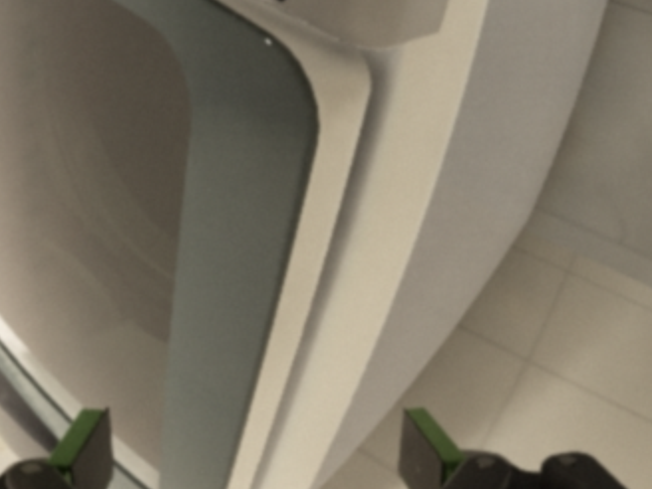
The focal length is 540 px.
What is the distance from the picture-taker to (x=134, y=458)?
313 mm

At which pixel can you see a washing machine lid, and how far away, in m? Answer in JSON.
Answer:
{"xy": [136, 245], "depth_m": 0.221}

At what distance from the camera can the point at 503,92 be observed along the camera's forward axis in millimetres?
311

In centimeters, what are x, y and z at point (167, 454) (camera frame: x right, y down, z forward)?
(-7.5, 10.7, 24.9)

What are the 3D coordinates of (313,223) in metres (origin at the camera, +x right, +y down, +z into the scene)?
(-0.004, -0.006, 0.160)

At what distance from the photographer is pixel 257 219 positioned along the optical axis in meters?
0.153

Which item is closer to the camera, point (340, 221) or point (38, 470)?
point (38, 470)

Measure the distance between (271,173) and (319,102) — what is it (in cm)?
2.4

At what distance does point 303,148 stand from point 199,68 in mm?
38

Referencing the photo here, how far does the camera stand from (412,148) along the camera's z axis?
0.199 metres

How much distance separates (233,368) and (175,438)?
7.6 cm

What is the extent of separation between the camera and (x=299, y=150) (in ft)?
0.446

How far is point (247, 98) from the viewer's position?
5.40 inches

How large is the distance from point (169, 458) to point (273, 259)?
0.153 m

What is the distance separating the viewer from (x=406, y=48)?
0.153m

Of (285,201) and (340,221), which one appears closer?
(285,201)

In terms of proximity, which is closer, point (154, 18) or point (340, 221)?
point (154, 18)

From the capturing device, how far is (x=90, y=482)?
0.121m
